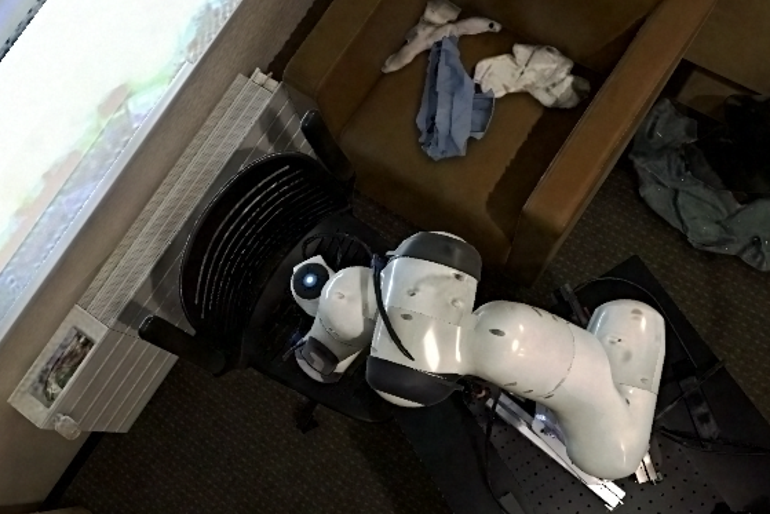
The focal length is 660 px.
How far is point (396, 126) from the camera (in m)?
1.80
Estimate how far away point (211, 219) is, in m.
1.37
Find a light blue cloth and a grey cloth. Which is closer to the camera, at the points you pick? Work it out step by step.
Light blue cloth: pixel (464, 116), depth ≈ 167.8 cm
Grey cloth: pixel (755, 228), depth ≈ 195.8 cm
Comparison: 167.8 < 195.8
Closer to the camera: light blue cloth
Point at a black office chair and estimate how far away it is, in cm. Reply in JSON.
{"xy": [164, 334], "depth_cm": 135.3}
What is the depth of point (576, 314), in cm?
131.8
